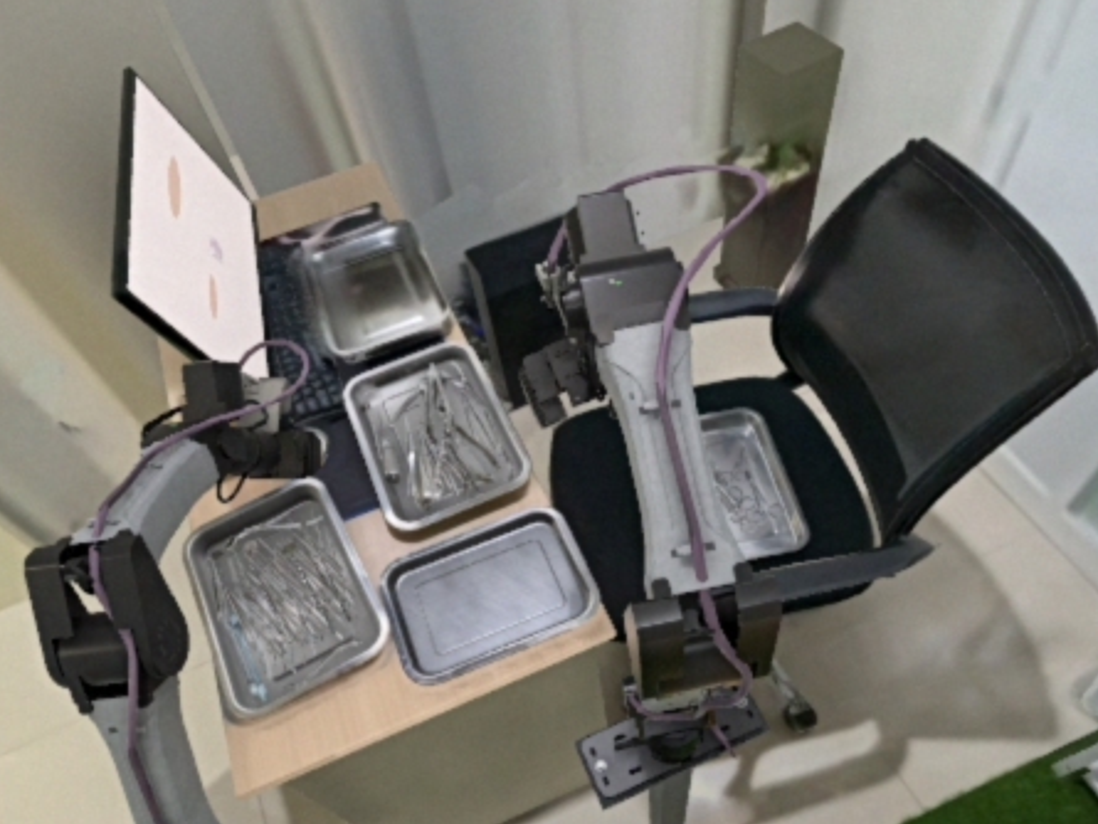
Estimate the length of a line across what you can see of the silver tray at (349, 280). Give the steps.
True span ≈ 20.6 cm
Edge pixels: (316, 310), (433, 272)
Span in the image = √((433 − 316)² + (310 − 272)²) = 123 px
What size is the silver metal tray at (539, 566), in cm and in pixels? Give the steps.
True span ≈ 26.0 cm
Edge pixels: (392, 630), (582, 557)
Span in the image = √((582 − 392)² + (630 − 557)²) = 204 px
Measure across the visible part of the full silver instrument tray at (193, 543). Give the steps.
True span ≈ 21.6 cm
Edge pixels: (205, 632), (359, 559)
Span in the image = √((359 − 205)² + (632 − 559)²) = 170 px
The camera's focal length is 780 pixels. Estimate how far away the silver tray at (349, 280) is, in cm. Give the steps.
Distance = focal length × true span ÷ span in the image = 780 × 20.6 ÷ 123 = 130.6 cm
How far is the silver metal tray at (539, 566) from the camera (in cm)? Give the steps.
Distance = focal length × true span ÷ span in the image = 780 × 26.0 ÷ 204 = 99.4 cm
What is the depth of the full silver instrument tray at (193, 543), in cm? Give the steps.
Distance = focal length × true span ÷ span in the image = 780 × 21.6 ÷ 170 = 99.1 cm
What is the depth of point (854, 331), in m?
1.215
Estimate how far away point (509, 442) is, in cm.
114.4
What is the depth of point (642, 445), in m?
0.503
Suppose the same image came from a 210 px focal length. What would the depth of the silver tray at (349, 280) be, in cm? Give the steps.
Distance = focal length × true span ÷ span in the image = 210 × 20.6 ÷ 123 = 35.2 cm
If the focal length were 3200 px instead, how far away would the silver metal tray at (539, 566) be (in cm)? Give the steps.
Distance = focal length × true span ÷ span in the image = 3200 × 26.0 ÷ 204 = 407.8 cm
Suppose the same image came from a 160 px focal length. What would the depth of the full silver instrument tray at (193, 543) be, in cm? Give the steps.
Distance = focal length × true span ÷ span in the image = 160 × 21.6 ÷ 170 = 20.3 cm
